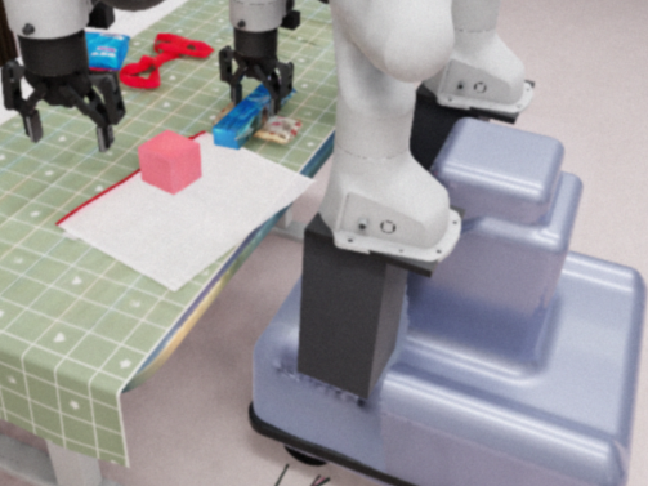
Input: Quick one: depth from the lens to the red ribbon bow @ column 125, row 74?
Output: 1.52 metres
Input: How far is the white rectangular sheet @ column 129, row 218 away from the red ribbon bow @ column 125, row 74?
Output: 0.47 metres
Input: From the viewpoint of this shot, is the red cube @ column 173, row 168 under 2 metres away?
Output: yes
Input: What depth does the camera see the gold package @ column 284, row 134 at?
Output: 1.37 metres
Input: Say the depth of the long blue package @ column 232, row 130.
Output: 1.30 metres
